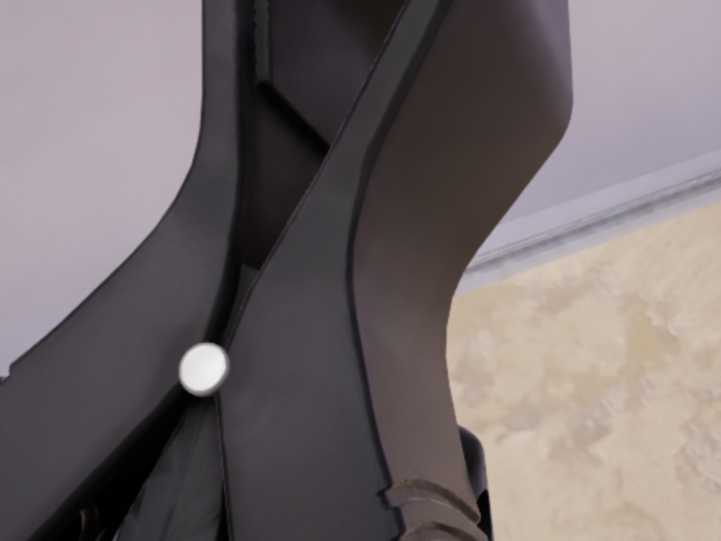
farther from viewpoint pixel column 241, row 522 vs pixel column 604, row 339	pixel column 604, row 339
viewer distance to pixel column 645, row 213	50.8 centimetres
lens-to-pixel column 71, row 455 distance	8.6 centimetres
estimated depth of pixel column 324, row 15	10.1 centimetres
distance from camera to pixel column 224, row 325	8.7 centimetres
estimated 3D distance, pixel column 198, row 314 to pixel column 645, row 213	44.2 centimetres
